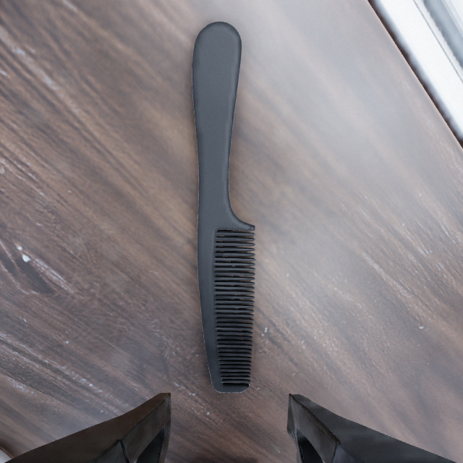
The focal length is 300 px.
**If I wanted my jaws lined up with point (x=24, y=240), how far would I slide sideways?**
It comes to 10.1 centimetres left.

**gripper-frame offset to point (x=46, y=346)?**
Move the gripper 10.5 centimetres left, 1.1 centimetres up and 4.0 centimetres forward.

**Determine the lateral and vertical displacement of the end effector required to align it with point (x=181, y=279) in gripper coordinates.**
Move 2.5 centimetres left and 5.3 centimetres up.

